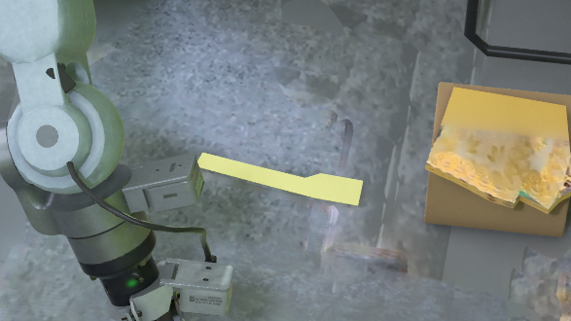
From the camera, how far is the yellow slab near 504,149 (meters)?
2.46 metres.
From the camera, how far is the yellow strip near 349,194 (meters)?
2.54 metres.
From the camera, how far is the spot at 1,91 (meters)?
2.61 metres.
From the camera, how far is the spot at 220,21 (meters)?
2.68 metres.
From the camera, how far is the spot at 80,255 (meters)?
2.18 metres.
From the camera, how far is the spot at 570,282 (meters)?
2.48 metres.
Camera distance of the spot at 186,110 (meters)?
2.60 metres.
